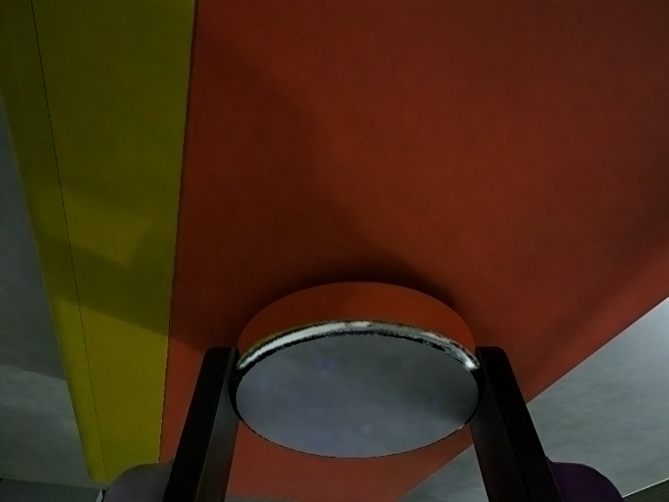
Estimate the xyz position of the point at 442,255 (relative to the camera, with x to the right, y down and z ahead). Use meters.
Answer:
(0.025, 0.001, 0.090)

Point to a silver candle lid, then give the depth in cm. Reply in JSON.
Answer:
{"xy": [402, 390], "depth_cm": 9.0}

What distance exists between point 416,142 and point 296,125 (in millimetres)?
22

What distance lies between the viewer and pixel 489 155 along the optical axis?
73mm

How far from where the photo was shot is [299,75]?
6.4cm

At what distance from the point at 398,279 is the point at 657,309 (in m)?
0.147

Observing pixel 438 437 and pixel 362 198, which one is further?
pixel 438 437

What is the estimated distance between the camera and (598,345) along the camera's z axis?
113 mm

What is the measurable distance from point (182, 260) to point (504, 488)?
8.6cm

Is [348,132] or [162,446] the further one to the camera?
[162,446]

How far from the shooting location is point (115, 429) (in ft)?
0.488

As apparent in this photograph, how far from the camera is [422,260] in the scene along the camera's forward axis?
9.1cm

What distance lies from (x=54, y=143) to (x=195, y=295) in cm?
4.5

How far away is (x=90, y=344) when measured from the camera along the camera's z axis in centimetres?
11.3

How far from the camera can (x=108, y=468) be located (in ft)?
0.573

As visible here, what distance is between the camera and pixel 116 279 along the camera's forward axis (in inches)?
3.74

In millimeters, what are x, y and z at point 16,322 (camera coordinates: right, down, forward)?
(-144, 32, 174)

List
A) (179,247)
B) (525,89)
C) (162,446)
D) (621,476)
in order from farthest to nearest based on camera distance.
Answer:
(621,476) → (162,446) → (179,247) → (525,89)
